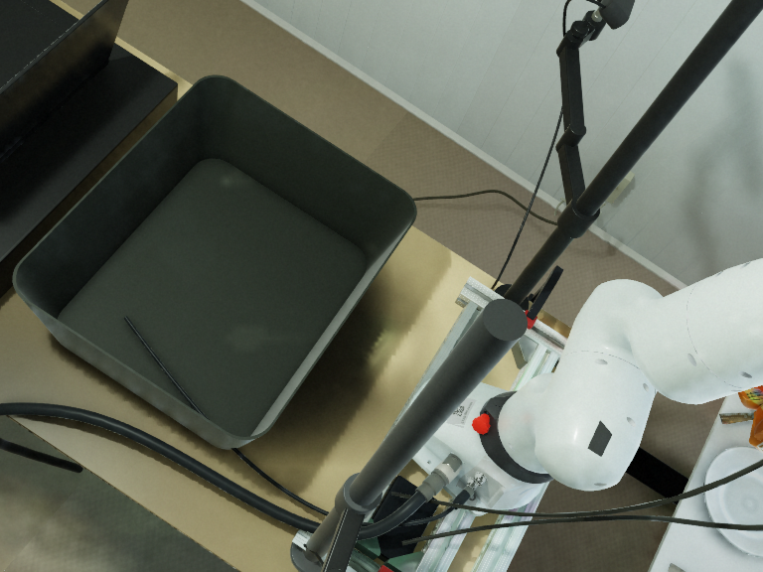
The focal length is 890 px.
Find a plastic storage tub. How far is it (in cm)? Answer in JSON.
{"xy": [293, 223], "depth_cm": 143.0}
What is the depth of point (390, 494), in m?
1.250
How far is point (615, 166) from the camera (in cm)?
111.0
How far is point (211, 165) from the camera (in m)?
1.439
